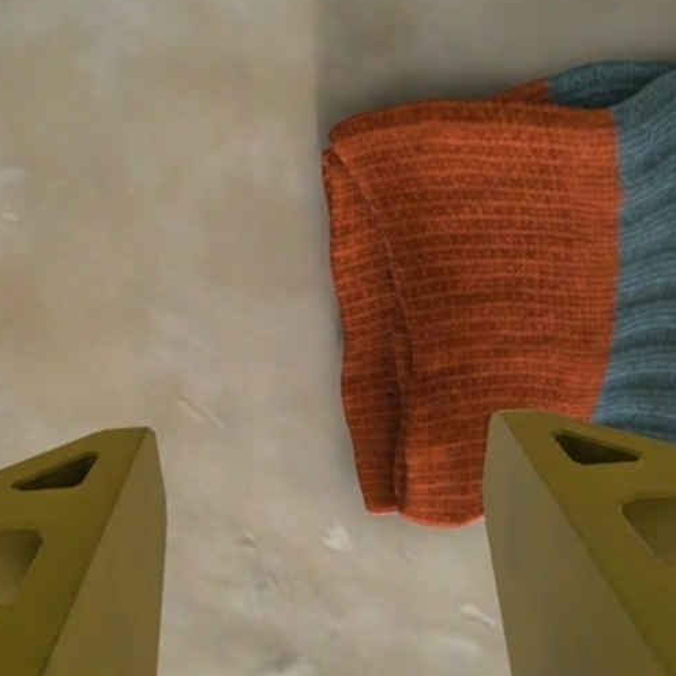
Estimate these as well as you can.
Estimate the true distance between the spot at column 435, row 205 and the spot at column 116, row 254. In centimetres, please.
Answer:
The distance of the spot at column 435, row 205 from the spot at column 116, row 254 is about 6.1 centimetres.
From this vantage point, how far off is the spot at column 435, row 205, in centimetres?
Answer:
Relative to the camera, the spot at column 435, row 205 sits at a depth of 16.8 centimetres.
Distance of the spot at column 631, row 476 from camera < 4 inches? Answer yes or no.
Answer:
yes
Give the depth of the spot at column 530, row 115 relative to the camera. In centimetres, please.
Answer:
In camera coordinates, the spot at column 530, row 115 has a depth of 15.8 centimetres.
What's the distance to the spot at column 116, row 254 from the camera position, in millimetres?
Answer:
Measured from the camera, the spot at column 116, row 254 is 181 millimetres away.
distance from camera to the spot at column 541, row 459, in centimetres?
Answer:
The spot at column 541, row 459 appears at a camera distance of 8.0 centimetres.
